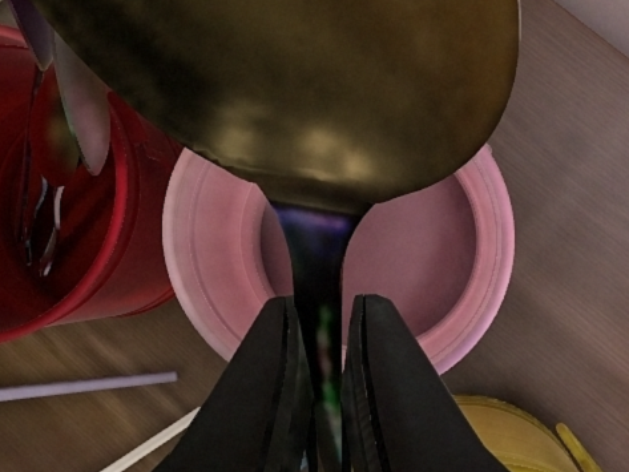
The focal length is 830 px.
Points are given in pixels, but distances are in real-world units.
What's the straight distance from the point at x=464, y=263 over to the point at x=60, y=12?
Roughly 26.3 cm in a straight line.
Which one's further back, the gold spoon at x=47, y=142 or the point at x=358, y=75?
The farther one is the gold spoon at x=47, y=142.
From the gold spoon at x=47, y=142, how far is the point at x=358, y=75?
Somewhere around 15.6 cm.
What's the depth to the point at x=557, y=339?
Its depth is about 31.7 cm.
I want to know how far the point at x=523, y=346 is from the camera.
31.9 cm from the camera.
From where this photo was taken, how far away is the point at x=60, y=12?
7.0 cm, roughly.
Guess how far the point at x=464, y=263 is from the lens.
Estimated at 31.9 cm.
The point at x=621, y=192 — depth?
31.3 cm, roughly.
